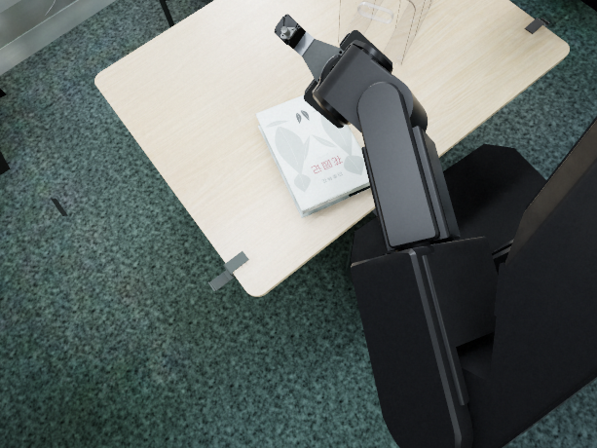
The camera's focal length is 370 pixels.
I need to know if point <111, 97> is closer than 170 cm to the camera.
yes
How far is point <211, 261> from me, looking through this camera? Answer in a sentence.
Looking through the camera, point <211, 261> is about 131.3 cm away.
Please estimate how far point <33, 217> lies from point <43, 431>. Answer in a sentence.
Measured in 3D, the distance from point <33, 217> to point <43, 431> is 74.6 cm.
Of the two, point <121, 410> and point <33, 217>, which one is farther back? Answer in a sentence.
Seen from the camera, of point <121, 410> and point <33, 217> the further one is point <33, 217>.
